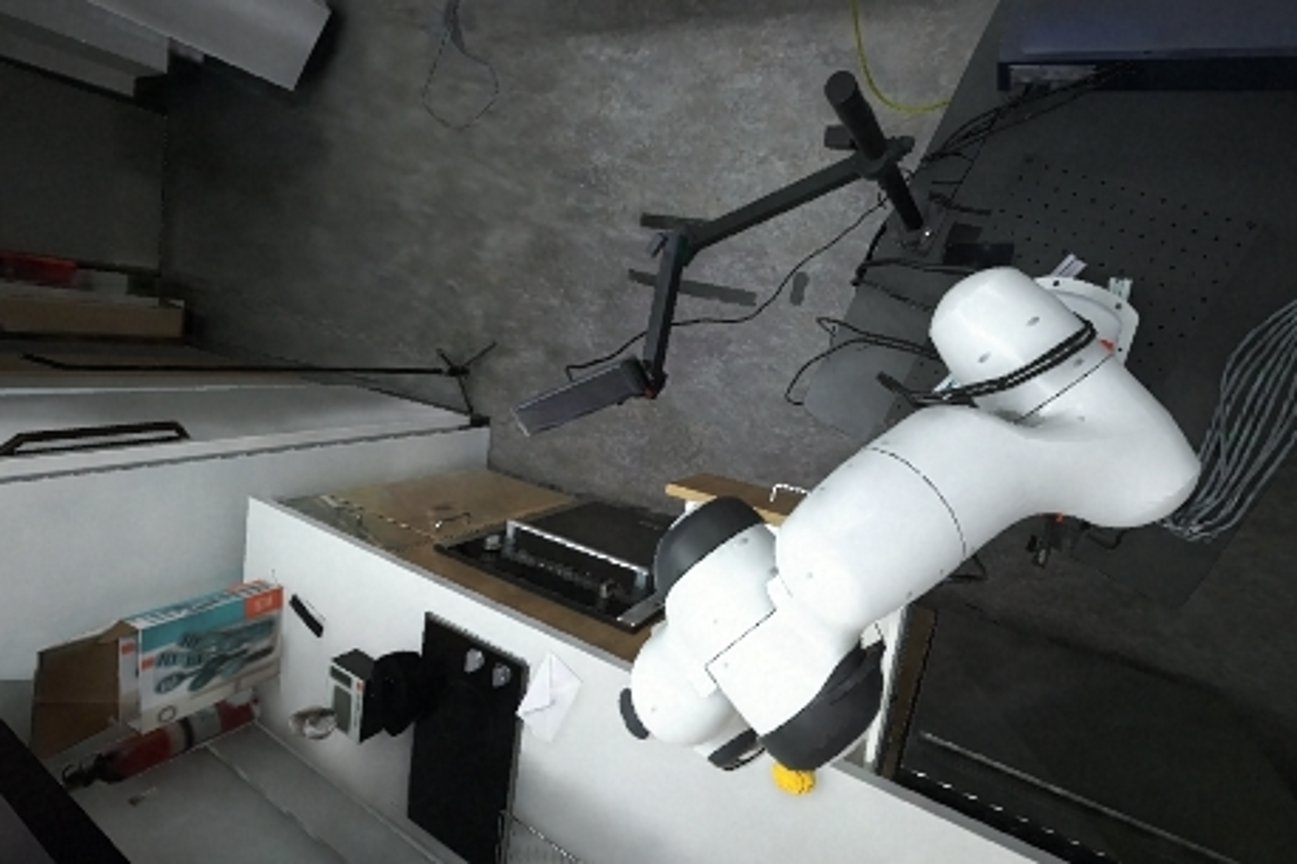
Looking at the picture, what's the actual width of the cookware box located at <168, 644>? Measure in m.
The real width of the cookware box located at <168, 644> is roughly 0.26 m.
